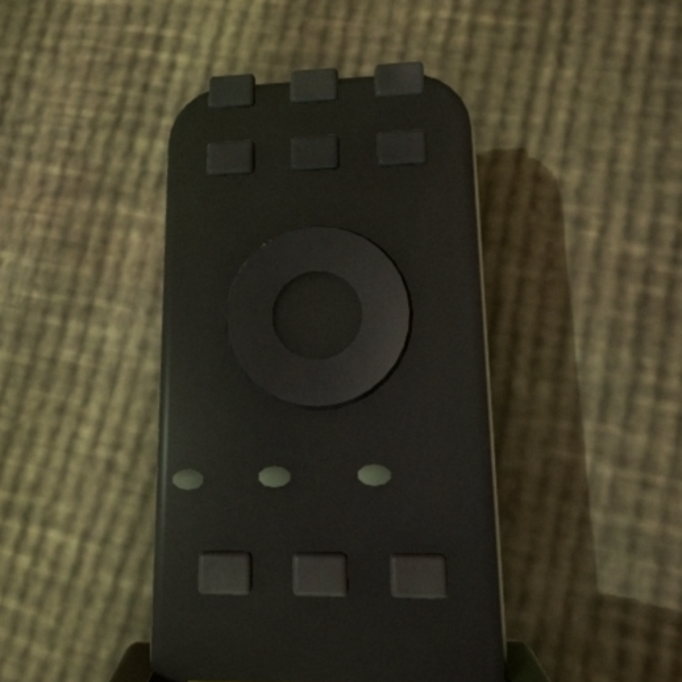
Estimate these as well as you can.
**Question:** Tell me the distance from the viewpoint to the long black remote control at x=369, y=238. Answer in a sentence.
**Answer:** From the lens, the long black remote control at x=369, y=238 is about 8.0 cm away.

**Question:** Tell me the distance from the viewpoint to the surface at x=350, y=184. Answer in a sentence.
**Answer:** From the lens, the surface at x=350, y=184 is about 8.2 cm away.

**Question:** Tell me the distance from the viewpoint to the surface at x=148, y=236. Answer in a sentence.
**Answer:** From the lens, the surface at x=148, y=236 is about 12.1 cm away.

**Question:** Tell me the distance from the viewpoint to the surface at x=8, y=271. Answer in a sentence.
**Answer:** From the lens, the surface at x=8, y=271 is about 12.2 cm away.

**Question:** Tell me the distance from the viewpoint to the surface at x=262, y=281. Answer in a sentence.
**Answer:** From the lens, the surface at x=262, y=281 is about 7.9 cm away.

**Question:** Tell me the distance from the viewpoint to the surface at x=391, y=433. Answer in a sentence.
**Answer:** From the lens, the surface at x=391, y=433 is about 7.6 cm away.

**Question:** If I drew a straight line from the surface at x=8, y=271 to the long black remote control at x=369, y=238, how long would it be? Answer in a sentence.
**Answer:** The actual distance between the surface at x=8, y=271 and the long black remote control at x=369, y=238 is close to 9.7 cm.

